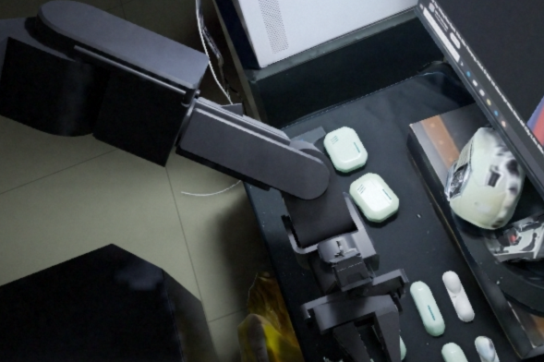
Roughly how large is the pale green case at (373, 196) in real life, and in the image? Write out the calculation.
Actual span ~ 5.9 cm
Endpoints: (359, 178), (389, 216)
Span in pixels = sqrt((389 - 359)**2 + (216 - 178)**2) = 48 px
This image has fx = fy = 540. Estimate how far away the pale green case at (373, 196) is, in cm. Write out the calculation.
Distance = focal length * actual span / span in pixels = 540 * 5.9 / 48 = 66.4 cm
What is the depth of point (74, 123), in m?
0.528
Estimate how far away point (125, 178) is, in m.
1.096
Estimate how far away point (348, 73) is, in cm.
76.0
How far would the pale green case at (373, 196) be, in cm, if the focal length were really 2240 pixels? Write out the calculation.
Distance = focal length * actual span / span in pixels = 2240 * 5.9 / 48 = 275.3 cm
